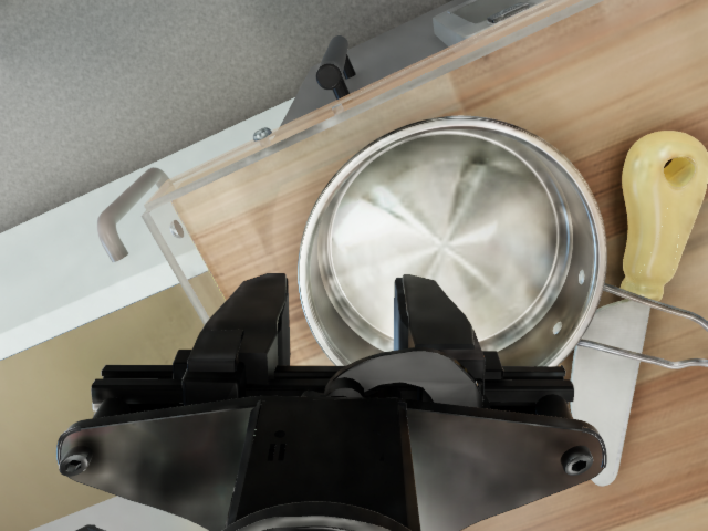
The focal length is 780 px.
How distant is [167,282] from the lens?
14.22 inches

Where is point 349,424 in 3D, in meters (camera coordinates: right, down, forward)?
(-0.001, 0.027, 0.133)

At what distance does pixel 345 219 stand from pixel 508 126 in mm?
67

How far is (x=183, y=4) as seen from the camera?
73.4cm

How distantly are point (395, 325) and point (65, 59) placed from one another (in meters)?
0.66

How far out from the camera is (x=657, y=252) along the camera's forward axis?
255 millimetres

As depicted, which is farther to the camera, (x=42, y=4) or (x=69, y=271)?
(x=42, y=4)

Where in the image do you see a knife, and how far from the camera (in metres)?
(659,218), 0.249 metres

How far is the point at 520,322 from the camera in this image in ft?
0.92

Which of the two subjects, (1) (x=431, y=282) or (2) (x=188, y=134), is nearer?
(1) (x=431, y=282)

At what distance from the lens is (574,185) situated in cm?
23.3

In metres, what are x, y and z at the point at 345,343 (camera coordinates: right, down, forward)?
(-0.003, 0.026, 0.264)

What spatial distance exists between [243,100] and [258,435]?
67.0 centimetres

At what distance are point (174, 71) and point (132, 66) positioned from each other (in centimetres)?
4.1

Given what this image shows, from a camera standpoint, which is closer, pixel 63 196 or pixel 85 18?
pixel 85 18

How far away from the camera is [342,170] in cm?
23.2

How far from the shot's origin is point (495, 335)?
0.923ft

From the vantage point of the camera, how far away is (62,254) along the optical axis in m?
0.50
